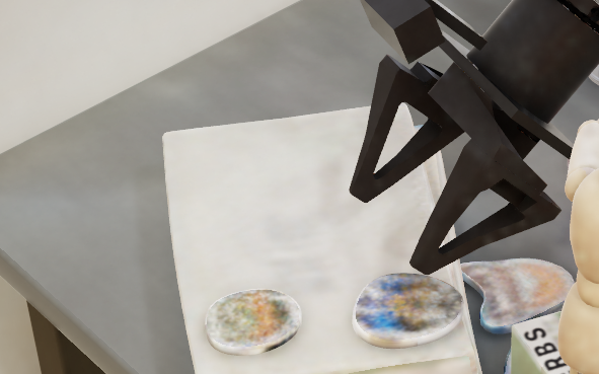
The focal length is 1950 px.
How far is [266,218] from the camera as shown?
115.5 cm

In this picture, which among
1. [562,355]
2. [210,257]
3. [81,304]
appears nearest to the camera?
[562,355]

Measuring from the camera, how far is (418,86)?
106.4cm

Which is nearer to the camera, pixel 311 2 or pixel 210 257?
pixel 210 257

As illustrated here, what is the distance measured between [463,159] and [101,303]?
0.32 meters

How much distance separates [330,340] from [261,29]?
42.2 cm

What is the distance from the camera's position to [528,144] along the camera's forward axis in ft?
3.44

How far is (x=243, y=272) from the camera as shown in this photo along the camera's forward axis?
1119 mm

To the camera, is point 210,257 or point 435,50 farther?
point 435,50

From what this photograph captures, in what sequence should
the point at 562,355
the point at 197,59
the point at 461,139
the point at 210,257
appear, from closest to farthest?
the point at 562,355 → the point at 210,257 → the point at 461,139 → the point at 197,59

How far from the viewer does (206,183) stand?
3.878ft

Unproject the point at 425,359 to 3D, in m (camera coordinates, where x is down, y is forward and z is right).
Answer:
(0.093, 1.058, 0.068)

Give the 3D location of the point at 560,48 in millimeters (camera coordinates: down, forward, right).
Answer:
(-72, 1007, 135)

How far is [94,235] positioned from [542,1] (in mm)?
392

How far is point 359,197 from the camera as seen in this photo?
1083 mm

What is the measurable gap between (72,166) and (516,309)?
332mm

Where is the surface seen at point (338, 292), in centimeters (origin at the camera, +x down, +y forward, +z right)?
(6.0, 110.2, 2.2)

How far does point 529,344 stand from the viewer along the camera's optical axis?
1.07 m

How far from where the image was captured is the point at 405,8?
968mm

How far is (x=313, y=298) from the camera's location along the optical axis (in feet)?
3.61

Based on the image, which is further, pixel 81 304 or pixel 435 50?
pixel 435 50

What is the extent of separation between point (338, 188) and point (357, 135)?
0.170ft

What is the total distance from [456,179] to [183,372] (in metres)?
0.26
